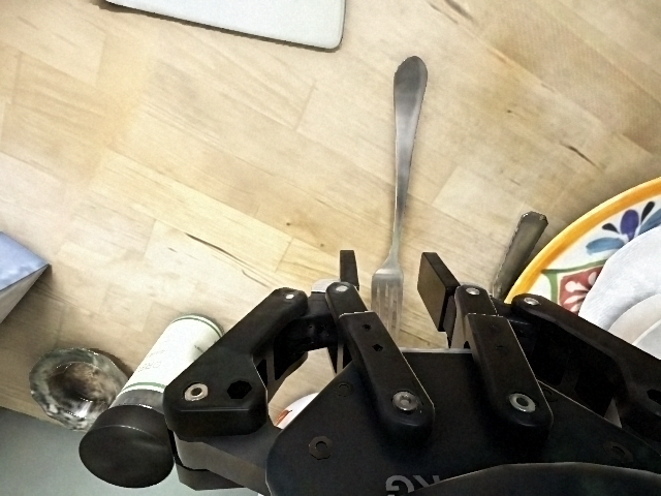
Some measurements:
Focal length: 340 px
Query: Along the direction of approach, how far does the silver spoon @ [518, 257] lie ahead of the tips, in inches?
Result: 3.1 inches
Query: How far up or down in the gripper frame must the TCP shift to be aligned with the silver fork @ [405, 78], in inches?
Result: 3.6 inches up
Query: Checking alignment with the silver fork @ [405, 78]: does the arm go left or right?
Result: right
Query: Which one's closer to my fingers, pixel [238, 278] or pixel [62, 176]?
Result: pixel [238, 278]
Query: from the fingertips, is pixel [252, 142] under 2.1 inches away
(Y/N)
Result: N
Query: In the approach direction, what's the distance between the fingertips and the silver fork @ [405, 78], in inches?
Result: 3.1 inches
Query: Operator question: is the silver spoon @ [518, 257] on the right of the gripper? (Y/N)
Result: Y
